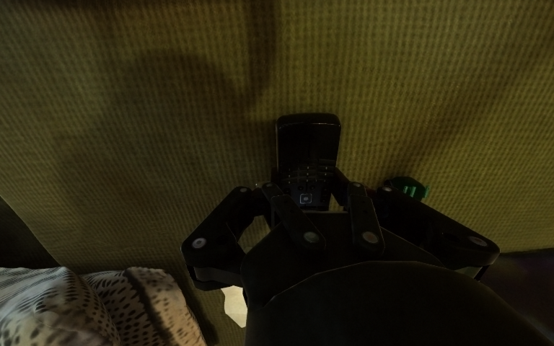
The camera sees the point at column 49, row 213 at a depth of 192 mm.
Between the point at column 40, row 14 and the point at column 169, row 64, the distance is 92 mm.
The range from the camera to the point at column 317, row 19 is 125 mm.
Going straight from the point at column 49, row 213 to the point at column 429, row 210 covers 366 mm.
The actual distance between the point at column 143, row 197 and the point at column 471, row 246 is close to 261 mm.
